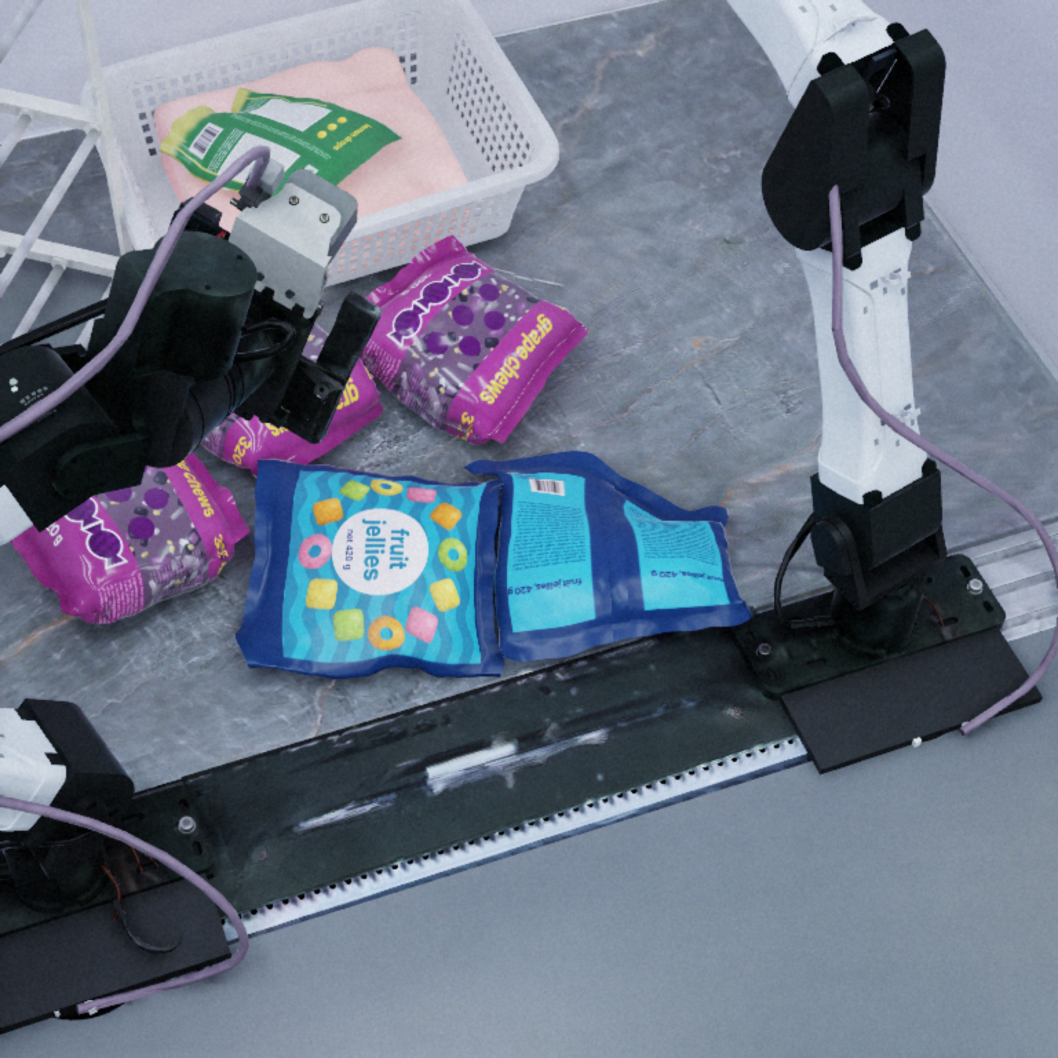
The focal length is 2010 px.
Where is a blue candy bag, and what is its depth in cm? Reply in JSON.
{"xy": [387, 559], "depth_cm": 147.2}
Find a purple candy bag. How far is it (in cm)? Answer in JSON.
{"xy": [460, 353], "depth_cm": 159.1}
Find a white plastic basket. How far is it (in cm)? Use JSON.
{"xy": [135, 164], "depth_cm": 178.5}
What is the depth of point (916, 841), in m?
1.397
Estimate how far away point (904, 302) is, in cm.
131.9
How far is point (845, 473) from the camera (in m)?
1.382
